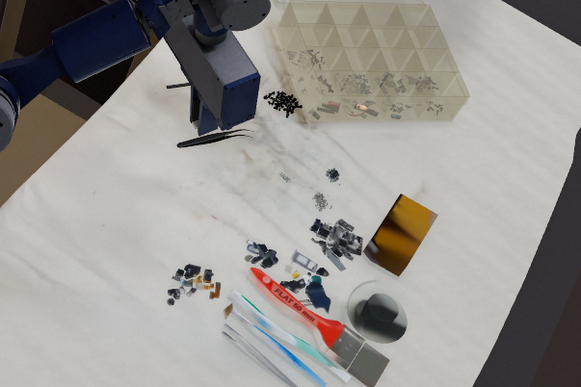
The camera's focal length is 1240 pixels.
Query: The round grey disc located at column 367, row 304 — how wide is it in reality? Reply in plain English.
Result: Around 0.08 m, I'd say.
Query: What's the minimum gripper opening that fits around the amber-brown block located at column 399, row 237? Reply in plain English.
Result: I'd say 0.06 m.
